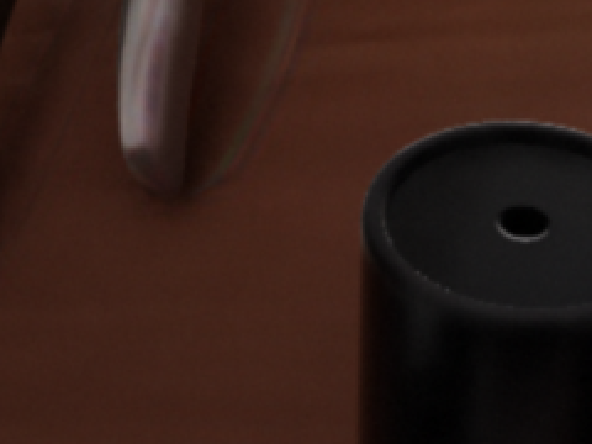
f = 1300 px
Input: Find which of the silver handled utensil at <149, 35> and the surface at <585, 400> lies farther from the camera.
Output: silver handled utensil at <149, 35>
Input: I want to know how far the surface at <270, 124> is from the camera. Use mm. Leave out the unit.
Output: 401
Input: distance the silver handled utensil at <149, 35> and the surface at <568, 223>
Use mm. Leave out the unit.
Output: 246
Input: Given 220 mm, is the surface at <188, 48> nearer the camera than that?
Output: No
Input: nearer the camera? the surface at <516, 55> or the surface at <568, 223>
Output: surface at <568, 223>
